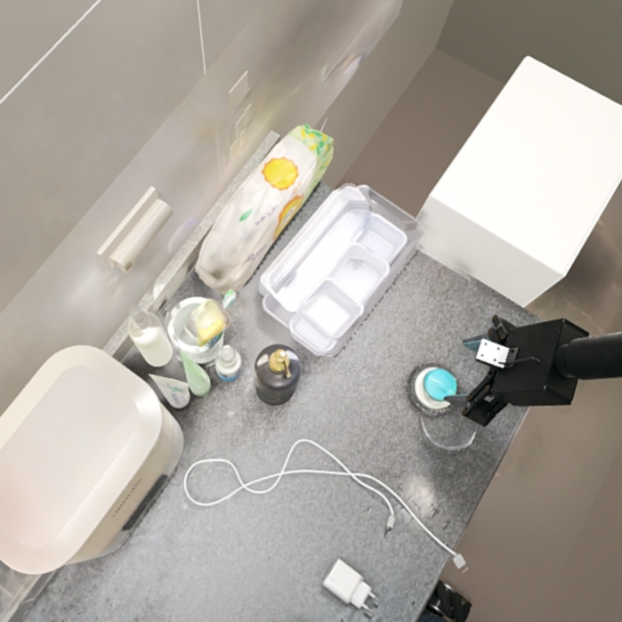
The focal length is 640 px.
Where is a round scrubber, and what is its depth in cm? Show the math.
Location: (430, 375)
Edges: (424, 413), (441, 364)
Apparent size = √((441 − 424)² + (413 − 364)²) = 52 px
Physical size ≈ 8.7 cm
Distance = focal length × physical size ÷ apparent size = 640 × 8.7 ÷ 52 = 107.1 cm
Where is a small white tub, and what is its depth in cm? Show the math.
Location: (316, 307)
Edges: (310, 291), (350, 327)
Apparent size = √((350 − 310)² + (327 − 291)²) = 54 px
Physical size ≈ 8.4 cm
Distance = focal length × physical size ÷ apparent size = 640 × 8.4 ÷ 54 = 99.6 cm
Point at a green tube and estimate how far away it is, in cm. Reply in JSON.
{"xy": [195, 376], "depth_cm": 94.2}
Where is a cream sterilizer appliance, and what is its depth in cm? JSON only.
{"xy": [151, 491], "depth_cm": 90.9}
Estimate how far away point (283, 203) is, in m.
1.034
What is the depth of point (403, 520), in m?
0.990
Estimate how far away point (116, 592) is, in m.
0.953
